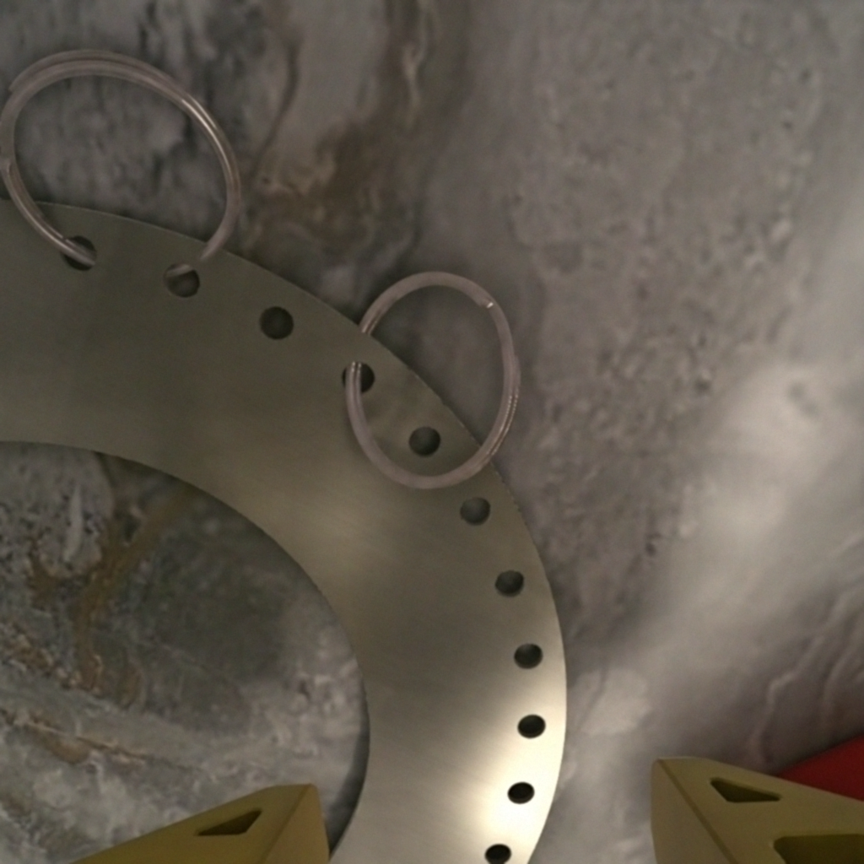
Query: Do the fingers need to come up or go down in the wrist cam's view to aim at the spot at (204, 499)? Answer in a sentence.
Result: In the camera picture, the jaws need to travel toward the spot at (204, 499) by going up.
Query: How far is the spot at (399, 521) from me, looking through this camera in m? Answer in a sentence.
Result: The camera is separated from the spot at (399, 521) by 0.095 meters.
Query: Left of the end effector or right of it, where's the spot at (399, 521)? Answer in a sentence.
Result: Relative to my fingers, the spot at (399, 521) is on my left.
